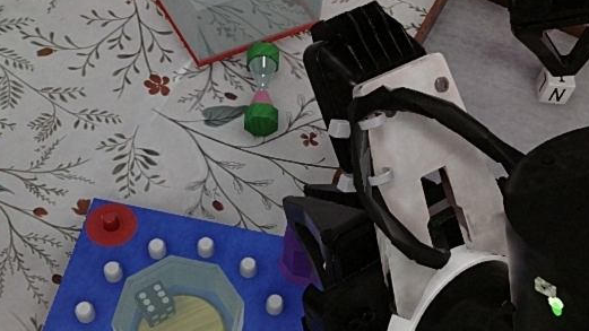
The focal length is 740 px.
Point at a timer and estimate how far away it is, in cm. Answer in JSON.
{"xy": [263, 109], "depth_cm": 47.6}
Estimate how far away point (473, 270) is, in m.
0.260
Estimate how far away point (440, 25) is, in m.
0.555
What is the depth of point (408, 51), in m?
0.247
